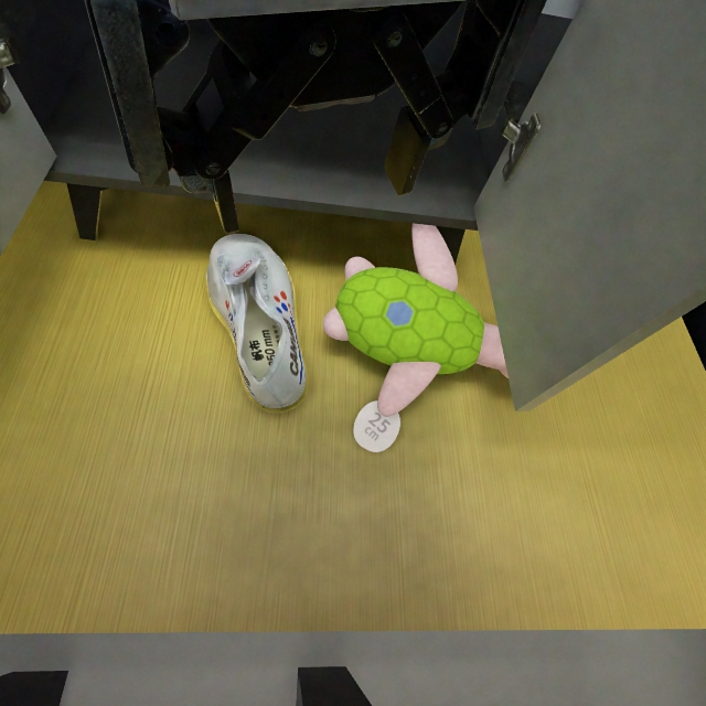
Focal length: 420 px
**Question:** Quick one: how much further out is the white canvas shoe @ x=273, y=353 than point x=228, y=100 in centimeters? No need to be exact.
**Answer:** 35 centimeters.

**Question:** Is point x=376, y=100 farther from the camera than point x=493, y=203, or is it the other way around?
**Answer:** Point x=376, y=100.

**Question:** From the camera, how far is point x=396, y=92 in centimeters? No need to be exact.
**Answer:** 57 centimeters.

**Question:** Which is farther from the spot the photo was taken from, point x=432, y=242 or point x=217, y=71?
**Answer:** Point x=432, y=242.

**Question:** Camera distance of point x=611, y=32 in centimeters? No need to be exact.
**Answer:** 28 centimeters.

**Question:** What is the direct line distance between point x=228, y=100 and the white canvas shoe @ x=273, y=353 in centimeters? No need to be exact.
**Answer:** 36 centimeters.

